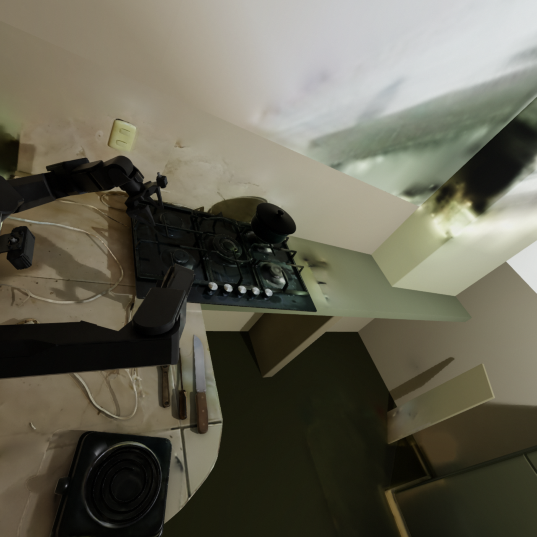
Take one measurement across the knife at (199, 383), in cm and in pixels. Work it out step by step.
Physical size ≈ 32.3 cm
Opposite edges: (196, 336), (203, 433)
Apparent size = √((203 − 196)² + (433 − 336)²) = 97 px
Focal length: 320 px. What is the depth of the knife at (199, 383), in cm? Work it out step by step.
Distance = focal length × physical size ÷ apparent size = 320 × 32.3 ÷ 97 = 106.6 cm
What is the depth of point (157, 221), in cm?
135.2
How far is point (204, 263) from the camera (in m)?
1.326
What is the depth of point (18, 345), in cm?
56.7
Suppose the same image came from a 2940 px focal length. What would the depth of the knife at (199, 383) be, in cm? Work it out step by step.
Distance = focal length × physical size ÷ apparent size = 2940 × 32.3 ÷ 97 = 979.0 cm
